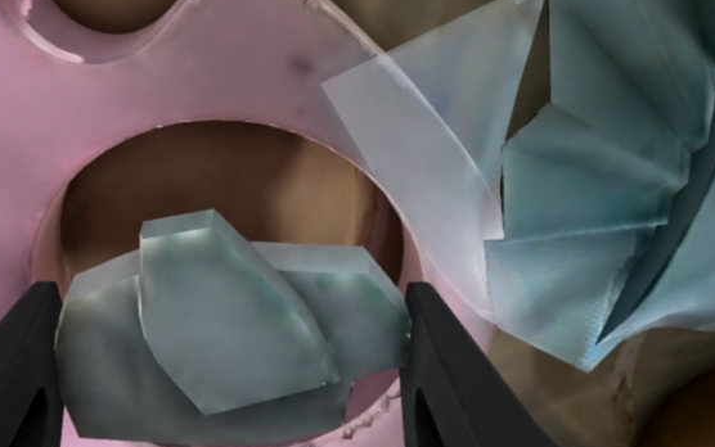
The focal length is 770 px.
The distance between the camera and the spot at pixel <97, 407> comes out to 112 mm.
A straight line from the spot at pixel <340, 135> to the spot at pixel <28, 117> would be 48 mm long.
From where the picture was taken, the spot at pixel <340, 135> is about 122 mm away.
The vector from the spot at pixel <198, 279> to the spot at pixel <97, 407> has a length of 31 mm.
